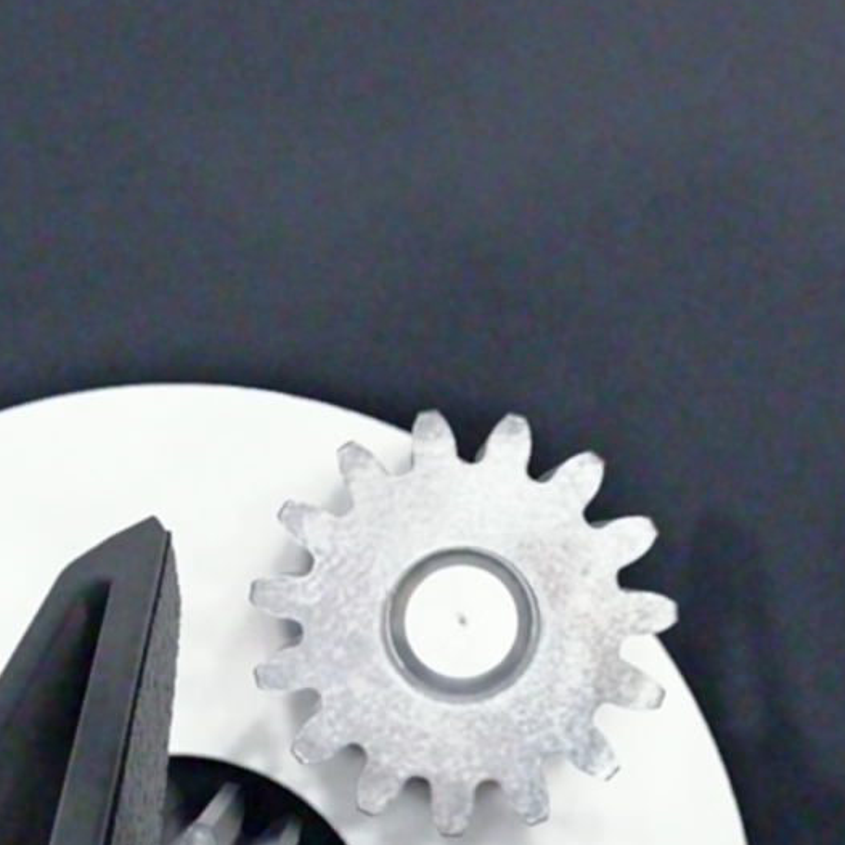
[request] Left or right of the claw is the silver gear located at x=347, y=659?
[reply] Left.
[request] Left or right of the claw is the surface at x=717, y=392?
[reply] Right.
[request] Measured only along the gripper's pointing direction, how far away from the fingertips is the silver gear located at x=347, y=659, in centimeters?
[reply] 0.6 cm.
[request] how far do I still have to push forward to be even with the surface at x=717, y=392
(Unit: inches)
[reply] 1.9 in.
